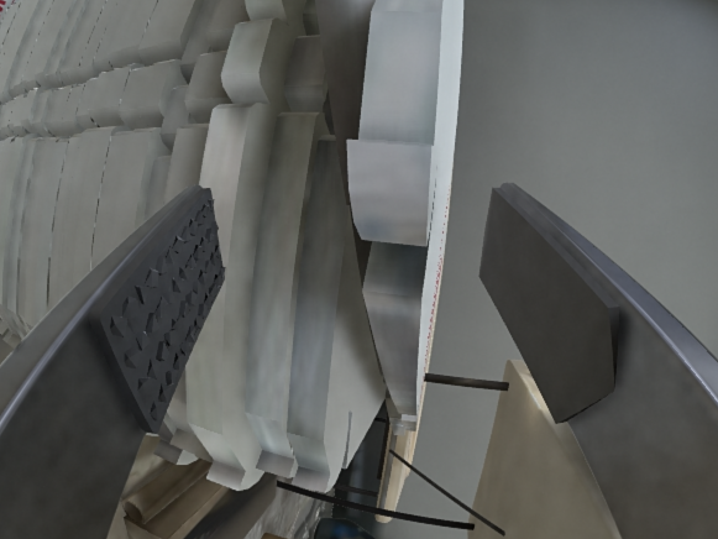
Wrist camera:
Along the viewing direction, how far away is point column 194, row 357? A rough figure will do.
13 cm
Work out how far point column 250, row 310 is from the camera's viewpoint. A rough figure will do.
14 cm
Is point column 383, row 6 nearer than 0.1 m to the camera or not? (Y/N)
Y
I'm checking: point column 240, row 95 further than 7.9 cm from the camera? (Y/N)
Y
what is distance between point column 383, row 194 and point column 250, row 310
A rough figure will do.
8 cm
